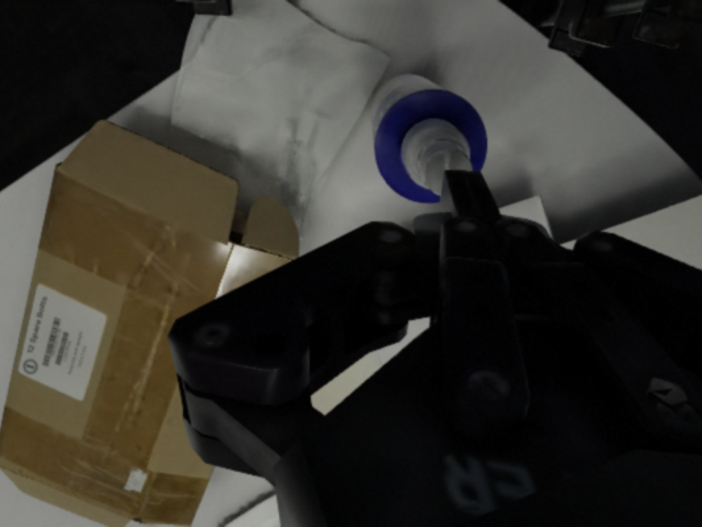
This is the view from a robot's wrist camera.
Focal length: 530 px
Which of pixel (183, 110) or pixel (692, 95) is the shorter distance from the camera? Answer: pixel (183, 110)
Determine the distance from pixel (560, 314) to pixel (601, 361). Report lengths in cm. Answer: 1.4
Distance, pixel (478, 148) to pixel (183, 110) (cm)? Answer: 21.8
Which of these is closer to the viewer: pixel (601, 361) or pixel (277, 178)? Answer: pixel (601, 361)
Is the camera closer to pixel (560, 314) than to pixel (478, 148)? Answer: yes
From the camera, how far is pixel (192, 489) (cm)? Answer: 41.6
